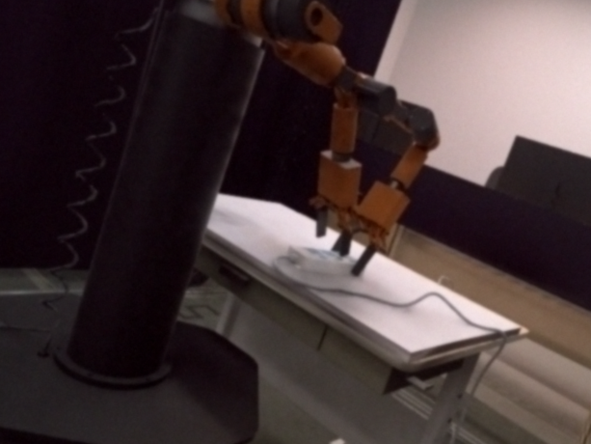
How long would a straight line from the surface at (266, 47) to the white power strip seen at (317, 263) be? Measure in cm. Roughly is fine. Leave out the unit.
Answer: 186
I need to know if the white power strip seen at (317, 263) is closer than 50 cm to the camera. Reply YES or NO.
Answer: NO
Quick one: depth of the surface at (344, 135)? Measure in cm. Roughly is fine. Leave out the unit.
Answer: 97
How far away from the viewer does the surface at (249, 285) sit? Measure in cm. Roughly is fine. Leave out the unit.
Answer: 104
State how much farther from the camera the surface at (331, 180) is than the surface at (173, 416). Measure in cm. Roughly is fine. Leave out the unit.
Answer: 14
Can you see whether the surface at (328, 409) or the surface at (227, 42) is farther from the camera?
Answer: surface at (328, 409)
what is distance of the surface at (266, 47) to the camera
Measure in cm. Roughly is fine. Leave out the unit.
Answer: 265
